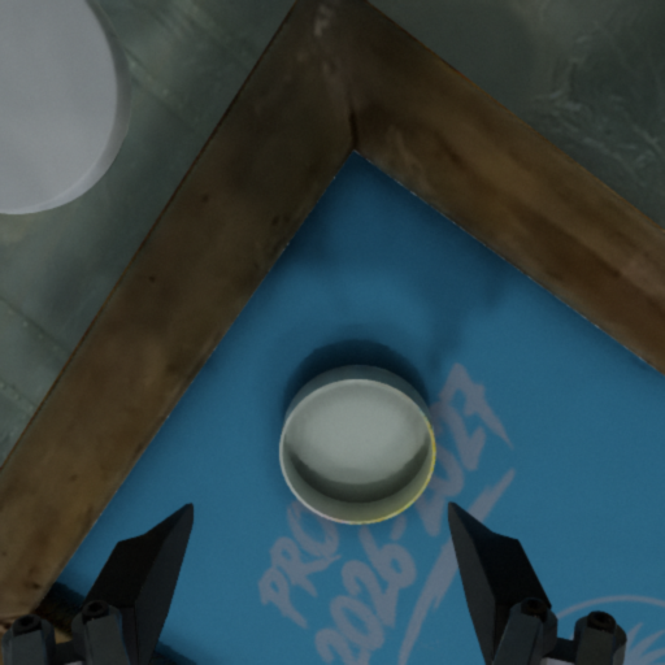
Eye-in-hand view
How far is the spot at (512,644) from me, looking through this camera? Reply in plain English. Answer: Looking through the camera, the spot at (512,644) is about 4.8 inches away.
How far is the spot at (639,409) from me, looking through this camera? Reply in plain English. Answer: Looking through the camera, the spot at (639,409) is about 10.0 inches away.
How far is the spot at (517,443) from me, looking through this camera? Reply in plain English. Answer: Looking through the camera, the spot at (517,443) is about 10.1 inches away.
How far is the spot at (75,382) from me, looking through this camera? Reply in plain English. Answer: Looking through the camera, the spot at (75,382) is about 9.4 inches away.
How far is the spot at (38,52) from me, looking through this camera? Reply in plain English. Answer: Looking through the camera, the spot at (38,52) is about 8.5 inches away.
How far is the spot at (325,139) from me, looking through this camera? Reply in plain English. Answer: Looking through the camera, the spot at (325,139) is about 8.5 inches away.
